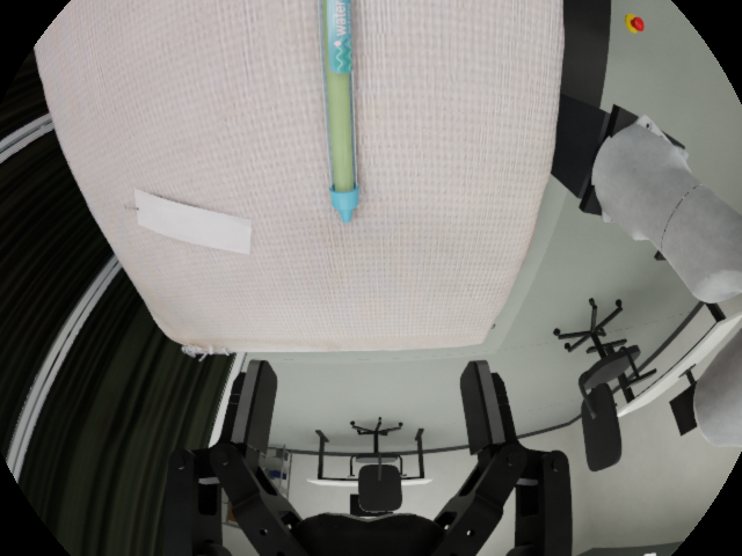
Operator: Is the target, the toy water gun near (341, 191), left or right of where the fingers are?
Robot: left
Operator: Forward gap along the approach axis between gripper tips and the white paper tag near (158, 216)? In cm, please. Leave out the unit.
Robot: 24.6
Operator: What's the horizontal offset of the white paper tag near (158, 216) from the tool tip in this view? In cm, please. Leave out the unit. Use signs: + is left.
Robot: 32.2
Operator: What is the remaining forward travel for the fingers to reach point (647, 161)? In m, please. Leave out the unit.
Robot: 0.181
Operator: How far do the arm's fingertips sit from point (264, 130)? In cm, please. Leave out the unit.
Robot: 28.2
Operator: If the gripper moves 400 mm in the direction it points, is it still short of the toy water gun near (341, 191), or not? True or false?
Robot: False.
